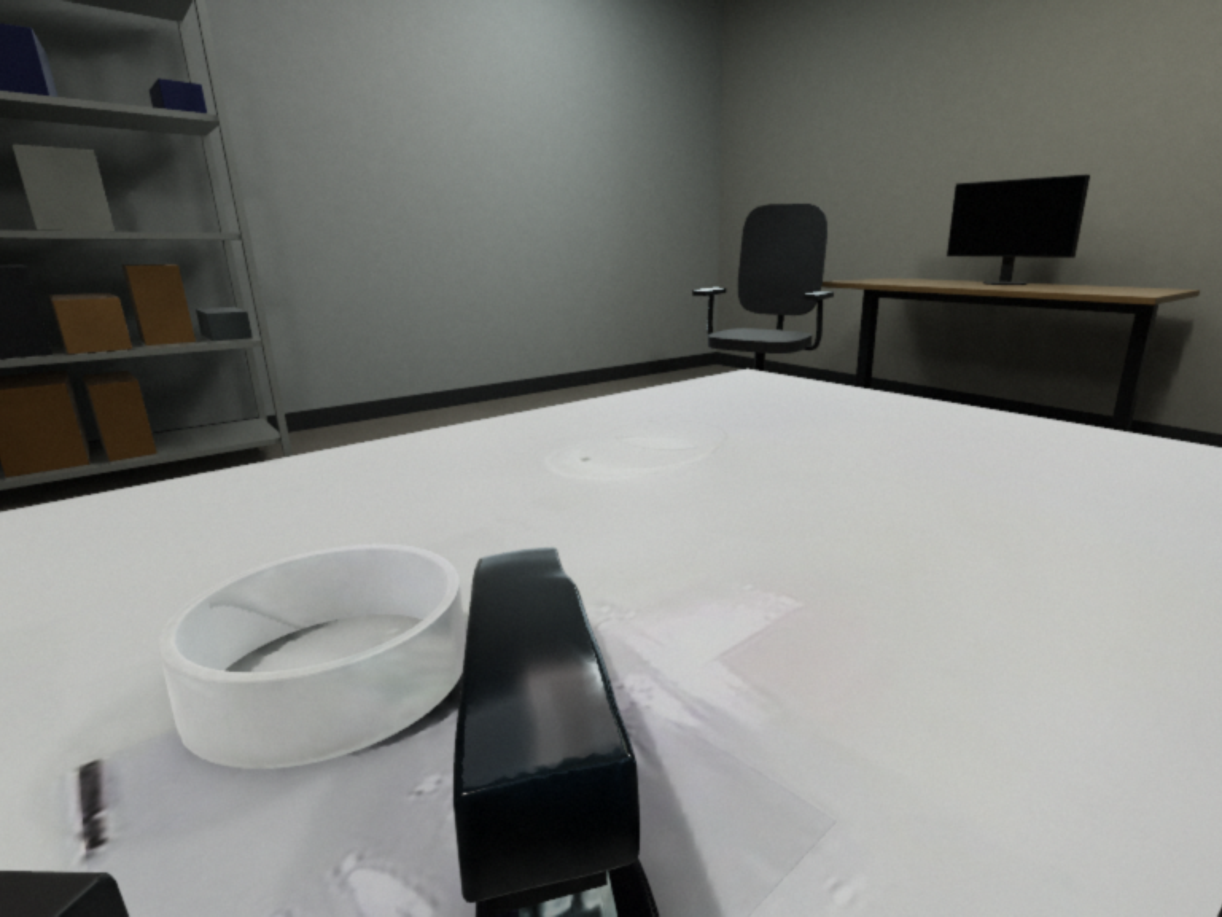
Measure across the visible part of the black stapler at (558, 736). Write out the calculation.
Real size: about 3.5 cm
Endpoints: (453, 752), (625, 727)
Size in pixels = sqrt((625 - 453)^2 + (752 - 727)^2) = 174 px
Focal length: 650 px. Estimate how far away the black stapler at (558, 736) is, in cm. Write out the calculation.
Distance from the camera = focal length * real size / size in pixels = 650 * 3.5 / 174 = 13.1 cm
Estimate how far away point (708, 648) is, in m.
0.27
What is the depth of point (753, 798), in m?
0.19
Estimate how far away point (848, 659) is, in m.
0.26
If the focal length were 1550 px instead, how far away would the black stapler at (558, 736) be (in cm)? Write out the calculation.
Distance from the camera = focal length * real size / size in pixels = 1550 * 3.5 / 174 = 31.2 cm
